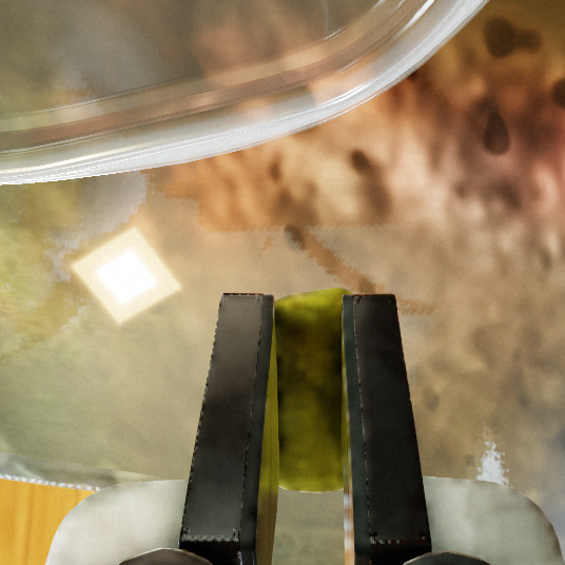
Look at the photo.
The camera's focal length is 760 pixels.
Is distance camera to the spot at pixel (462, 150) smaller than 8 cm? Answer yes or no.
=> No.
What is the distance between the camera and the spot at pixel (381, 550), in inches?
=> 2.6 in.
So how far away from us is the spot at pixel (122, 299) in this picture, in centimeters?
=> 21.5 cm.
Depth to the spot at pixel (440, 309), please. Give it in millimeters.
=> 214 mm.
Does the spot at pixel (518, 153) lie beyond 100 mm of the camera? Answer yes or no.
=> Yes.
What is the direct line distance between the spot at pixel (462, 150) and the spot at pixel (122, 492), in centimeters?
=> 14.4 cm.
